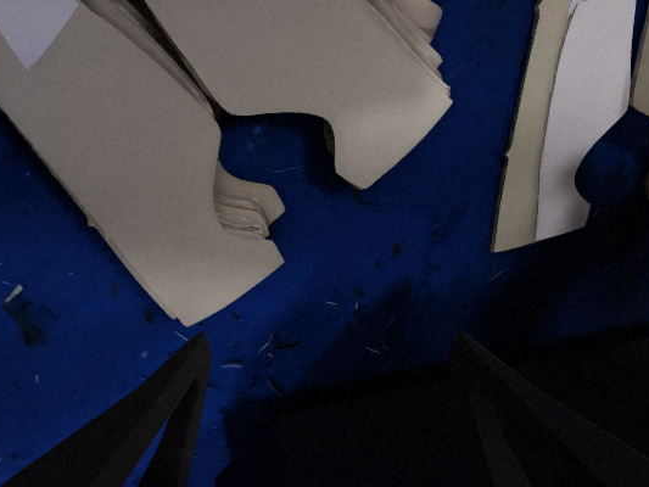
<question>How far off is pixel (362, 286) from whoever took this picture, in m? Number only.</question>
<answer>0.325</answer>
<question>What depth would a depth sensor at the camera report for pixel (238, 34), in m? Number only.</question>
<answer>0.201</answer>
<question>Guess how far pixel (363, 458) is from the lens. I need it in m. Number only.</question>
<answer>0.272</answer>
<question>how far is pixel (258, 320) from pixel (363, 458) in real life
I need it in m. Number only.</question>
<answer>0.135</answer>
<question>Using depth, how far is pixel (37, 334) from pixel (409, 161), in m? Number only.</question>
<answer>0.317</answer>
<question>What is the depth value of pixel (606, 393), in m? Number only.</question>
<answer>0.323</answer>
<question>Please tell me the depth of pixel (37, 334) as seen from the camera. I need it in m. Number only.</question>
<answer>0.270</answer>
